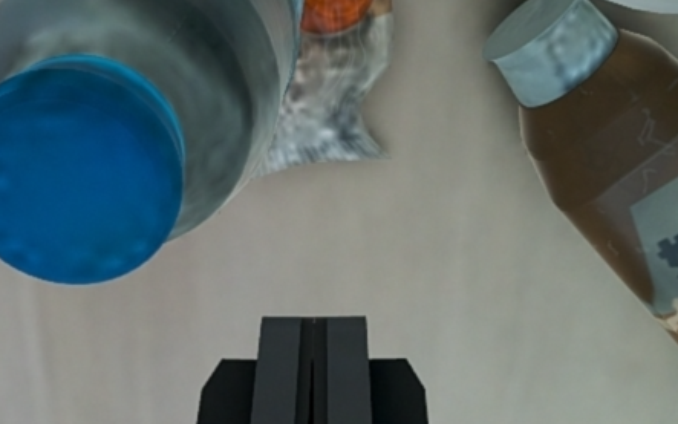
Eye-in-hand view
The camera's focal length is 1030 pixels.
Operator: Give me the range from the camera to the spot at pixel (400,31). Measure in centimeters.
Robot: 31.2 cm.
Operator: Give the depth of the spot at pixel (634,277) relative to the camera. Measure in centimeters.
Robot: 29.1 cm.
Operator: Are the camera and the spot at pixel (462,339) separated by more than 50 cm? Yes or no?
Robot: No.
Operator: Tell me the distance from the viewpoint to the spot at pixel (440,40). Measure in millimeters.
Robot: 314 mm.
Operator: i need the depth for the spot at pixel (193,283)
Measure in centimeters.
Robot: 34.5 cm.
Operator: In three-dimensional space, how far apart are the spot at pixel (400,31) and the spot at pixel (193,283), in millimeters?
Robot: 108 mm.
